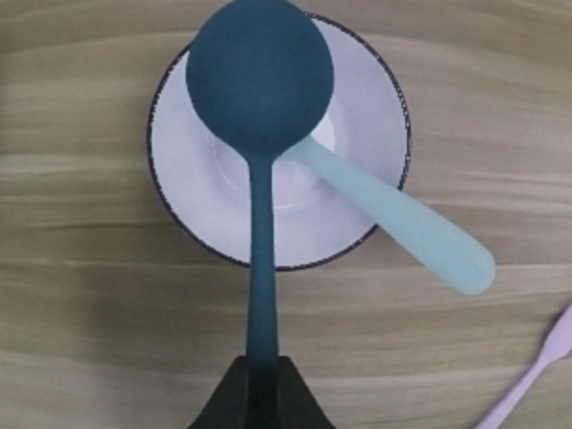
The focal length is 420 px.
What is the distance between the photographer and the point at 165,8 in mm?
216

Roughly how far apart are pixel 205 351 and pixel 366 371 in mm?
108

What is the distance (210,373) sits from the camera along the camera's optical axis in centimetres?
25.7

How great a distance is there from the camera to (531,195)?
246 mm

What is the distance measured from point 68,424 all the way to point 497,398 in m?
0.333

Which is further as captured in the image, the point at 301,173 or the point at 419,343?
the point at 419,343

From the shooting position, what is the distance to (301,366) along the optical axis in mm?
259

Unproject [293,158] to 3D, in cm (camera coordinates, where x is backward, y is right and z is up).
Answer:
(-19.9, 0.4, 2.7)

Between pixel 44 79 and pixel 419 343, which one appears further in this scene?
pixel 419 343

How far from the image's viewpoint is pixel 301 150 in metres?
0.199

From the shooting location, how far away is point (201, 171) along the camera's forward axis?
0.219 meters

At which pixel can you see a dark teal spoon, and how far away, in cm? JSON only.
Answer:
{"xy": [237, 92], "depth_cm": 11.4}

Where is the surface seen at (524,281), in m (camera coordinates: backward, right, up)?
(-0.257, 0.167, -0.045)

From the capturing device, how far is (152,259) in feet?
0.791

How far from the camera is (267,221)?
0.103 meters

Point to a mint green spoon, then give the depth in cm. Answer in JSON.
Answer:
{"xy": [439, 255], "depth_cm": 16.2}

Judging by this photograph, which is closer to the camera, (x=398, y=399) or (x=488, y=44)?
(x=488, y=44)

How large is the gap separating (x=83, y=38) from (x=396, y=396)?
311mm

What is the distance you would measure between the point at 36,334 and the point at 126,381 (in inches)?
2.87

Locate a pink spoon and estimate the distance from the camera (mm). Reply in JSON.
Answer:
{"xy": [559, 336], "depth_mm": 254}
